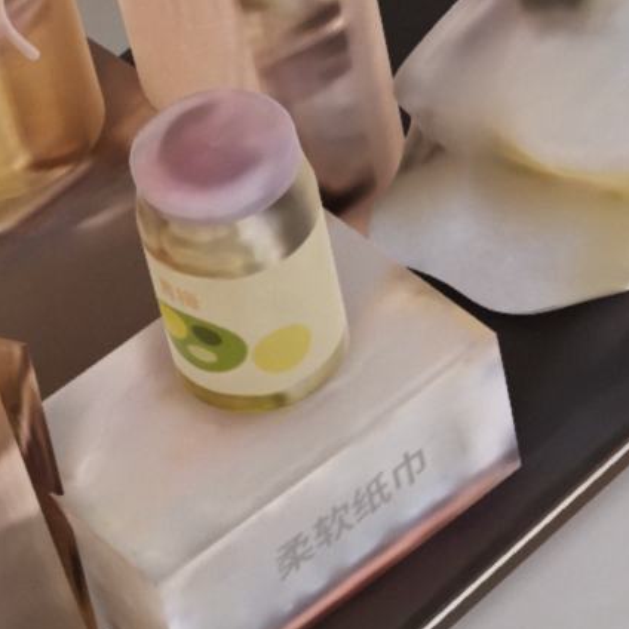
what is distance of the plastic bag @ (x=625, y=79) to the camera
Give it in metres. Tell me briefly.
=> Looks like 1.73 metres.
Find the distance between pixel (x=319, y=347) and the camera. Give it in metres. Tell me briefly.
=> Maybe 1.62 metres.
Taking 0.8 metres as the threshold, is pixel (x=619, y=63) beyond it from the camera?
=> Yes.
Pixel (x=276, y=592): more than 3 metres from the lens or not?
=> No.
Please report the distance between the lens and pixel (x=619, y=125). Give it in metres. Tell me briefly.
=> Estimated at 1.72 metres.
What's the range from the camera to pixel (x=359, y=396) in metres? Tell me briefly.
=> Approximately 1.63 metres.
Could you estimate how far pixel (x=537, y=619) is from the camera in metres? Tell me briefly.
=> Its depth is about 1.74 metres.
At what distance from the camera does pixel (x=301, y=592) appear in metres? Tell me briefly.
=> Maybe 1.64 metres.
